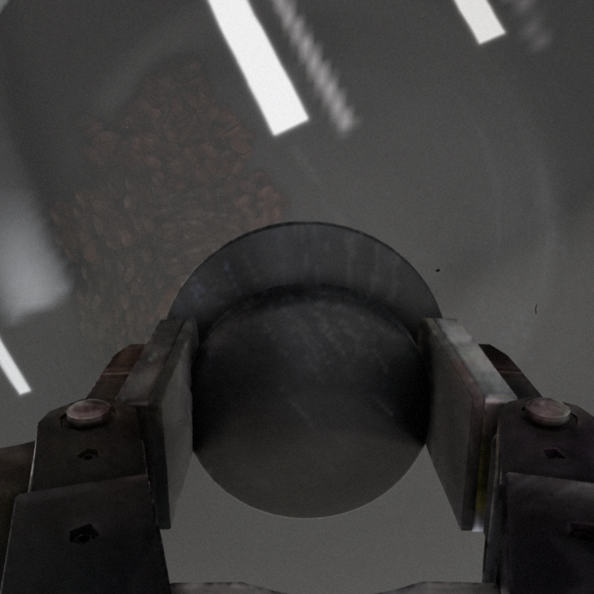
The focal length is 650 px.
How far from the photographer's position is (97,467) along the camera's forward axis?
71 mm

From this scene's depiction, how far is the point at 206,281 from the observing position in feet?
0.42

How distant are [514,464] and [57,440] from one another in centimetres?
5.3

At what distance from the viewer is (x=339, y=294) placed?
0.365 feet

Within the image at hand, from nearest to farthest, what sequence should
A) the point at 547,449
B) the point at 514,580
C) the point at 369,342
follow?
1. the point at 514,580
2. the point at 547,449
3. the point at 369,342

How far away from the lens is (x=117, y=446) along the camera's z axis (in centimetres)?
7.5

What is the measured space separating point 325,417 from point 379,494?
0.02 m

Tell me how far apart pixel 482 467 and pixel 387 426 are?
2.2cm

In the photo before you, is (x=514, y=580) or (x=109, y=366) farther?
(x=109, y=366)

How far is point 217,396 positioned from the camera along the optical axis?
0.11 m

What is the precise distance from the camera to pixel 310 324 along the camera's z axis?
0.11 metres

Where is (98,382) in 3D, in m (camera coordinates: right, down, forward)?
(-0.032, 0.014, 0.104)

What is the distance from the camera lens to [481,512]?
0.314 ft

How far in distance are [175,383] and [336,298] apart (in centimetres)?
3.0

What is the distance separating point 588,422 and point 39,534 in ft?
0.21

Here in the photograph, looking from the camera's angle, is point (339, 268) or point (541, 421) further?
point (339, 268)

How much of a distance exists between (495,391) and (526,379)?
0.051ft

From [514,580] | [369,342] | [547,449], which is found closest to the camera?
[514,580]

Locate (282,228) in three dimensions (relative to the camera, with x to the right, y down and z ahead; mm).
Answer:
(-3, -13, 127)

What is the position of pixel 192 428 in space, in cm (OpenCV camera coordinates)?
(-1.8, 2.3, 11.5)

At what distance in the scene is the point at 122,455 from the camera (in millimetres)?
74

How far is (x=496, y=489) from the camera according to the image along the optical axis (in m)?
0.07

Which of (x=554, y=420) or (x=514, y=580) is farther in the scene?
(x=554, y=420)
